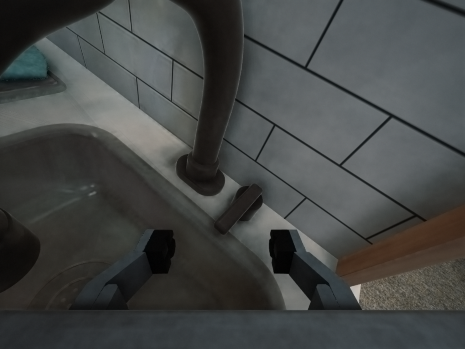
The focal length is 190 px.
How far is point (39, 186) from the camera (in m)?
0.16
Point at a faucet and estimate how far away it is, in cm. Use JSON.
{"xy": [225, 76], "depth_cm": 9.1}
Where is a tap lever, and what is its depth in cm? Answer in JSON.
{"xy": [240, 204], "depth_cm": 12.7}
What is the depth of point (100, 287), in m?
0.08
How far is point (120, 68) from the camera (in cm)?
18.9
